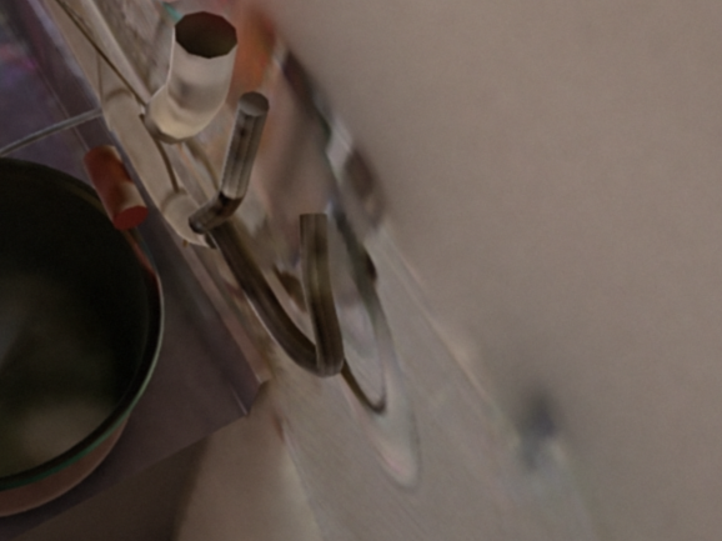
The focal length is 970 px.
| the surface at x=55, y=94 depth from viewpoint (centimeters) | 84.7 |
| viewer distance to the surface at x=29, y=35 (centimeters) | 84.8 |
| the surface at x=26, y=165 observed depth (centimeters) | 65.9 |
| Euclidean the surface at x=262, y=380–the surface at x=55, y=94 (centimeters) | 34.4 |
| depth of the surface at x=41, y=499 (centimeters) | 64.7 |
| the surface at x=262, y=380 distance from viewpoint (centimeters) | 70.2 |
